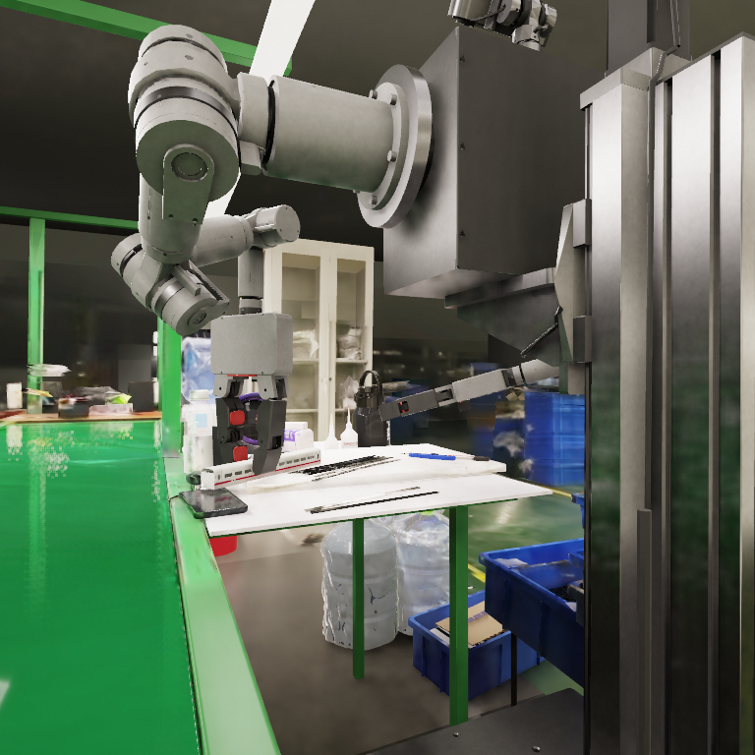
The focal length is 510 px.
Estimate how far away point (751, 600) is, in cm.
38.0
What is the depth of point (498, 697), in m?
1.55
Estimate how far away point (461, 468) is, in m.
1.10
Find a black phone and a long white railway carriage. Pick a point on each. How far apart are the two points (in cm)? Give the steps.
Black phone: at (208, 507), depth ≈ 79.1 cm
Long white railway carriage: at (214, 481), depth ≈ 88.9 cm
Gap across the image ≈ 3.2 cm
Depth gap = 88.9 − 79.1 = 9.8 cm
Total distance = √(gap across the image² + depth gap²) = √(3.2² + 9.8²) = 10.3 cm
